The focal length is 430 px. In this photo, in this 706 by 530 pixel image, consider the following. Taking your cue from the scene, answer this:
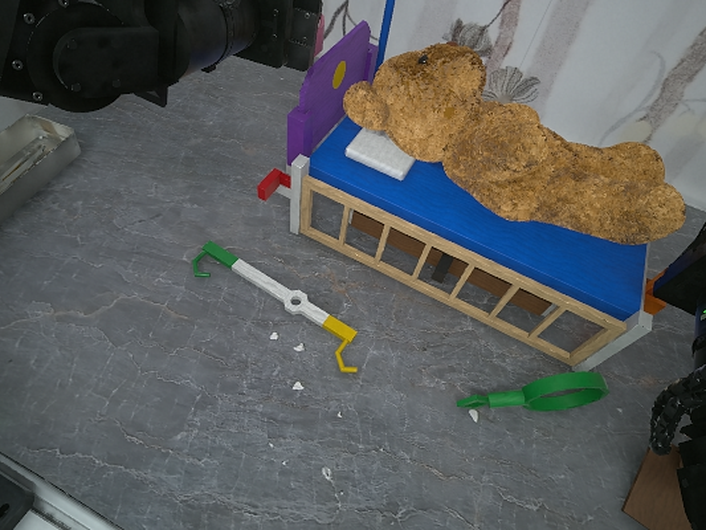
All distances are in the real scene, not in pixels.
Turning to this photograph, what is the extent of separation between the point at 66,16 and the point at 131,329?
12.23 inches

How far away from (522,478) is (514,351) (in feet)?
0.431

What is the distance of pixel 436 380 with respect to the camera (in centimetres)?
45.5

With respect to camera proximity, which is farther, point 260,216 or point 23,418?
point 260,216

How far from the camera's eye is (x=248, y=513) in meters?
0.366

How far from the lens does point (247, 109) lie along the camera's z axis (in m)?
0.665

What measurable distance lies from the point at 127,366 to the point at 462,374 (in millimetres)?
340

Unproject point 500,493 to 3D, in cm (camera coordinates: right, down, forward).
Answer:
(13.6, 21.1, 40.1)

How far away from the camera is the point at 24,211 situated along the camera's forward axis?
507 mm

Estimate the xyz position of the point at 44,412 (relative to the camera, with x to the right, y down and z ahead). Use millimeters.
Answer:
(-278, 133, 389)

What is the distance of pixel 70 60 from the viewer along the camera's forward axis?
8.64 inches

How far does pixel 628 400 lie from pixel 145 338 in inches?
20.33

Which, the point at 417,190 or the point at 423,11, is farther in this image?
the point at 423,11

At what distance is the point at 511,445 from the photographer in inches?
16.79

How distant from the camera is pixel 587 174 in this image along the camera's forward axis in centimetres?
39.8

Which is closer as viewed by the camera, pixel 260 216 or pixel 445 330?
pixel 445 330

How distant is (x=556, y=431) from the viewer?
441 mm
